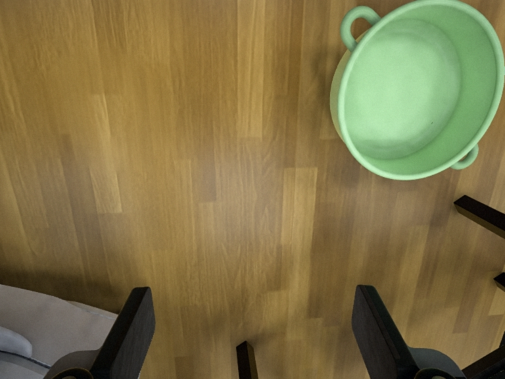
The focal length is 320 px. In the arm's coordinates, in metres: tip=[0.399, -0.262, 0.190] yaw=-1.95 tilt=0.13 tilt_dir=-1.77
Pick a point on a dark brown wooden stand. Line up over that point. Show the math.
Dark brown wooden stand: pixel (490, 220)
Going straight down, the gripper lands at: (225, 151)
Gap right in the image: about 0.298 m
Gap up in the image: about -0.074 m
Image right, in the arm's axes = (cos(yaw), sin(yaw)) = (cos(-1.95), sin(-1.95)) = (-0.370, -0.929)
Image up, in the arm's axes = (-sin(yaw), cos(yaw)) = (0.929, -0.370)
Move = gap right * image right + gap up * image up = 0.298 * (-0.370, -0.929) + (-0.074) * (0.929, -0.370) = (-0.179, -0.249) m
New position = tip + move = (0.399, -0.262) + (-0.179, -0.249) = (0.220, -0.511) m
Length of the move = sqrt((-0.179)^2 + (-0.249)^2) = 0.307 m
Lined up before the move (within 0.02 m)? 0.307 >= 0.02, so no
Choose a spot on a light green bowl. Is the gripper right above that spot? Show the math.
Light green bowl: pixel (387, 106)
Going straight down, the gripper lands at: (225, 151)
Gap right in the image: about 0.169 m
Gap up in the image: about 0.050 m
Image right, in the arm's axes = (cos(yaw), sin(yaw)) = (cos(-1.95), sin(-1.95)) = (-0.370, -0.929)
Image up, in the arm's axes = (-sin(yaw), cos(yaw)) = (0.929, -0.370)
Move = gap right * image right + gap up * image up = 0.169 * (-0.370, -0.929) + 0.050 * (0.929, -0.370) = (-0.016, -0.176) m
New position = tip + move = (0.399, -0.262) + (-0.016, -0.176) = (0.383, -0.438) m
Length of the move = sqrt((-0.016)^2 + (-0.176)^2) = 0.177 m
Lined up (within 0.02 m)? 0.177 >= 0.02, so no
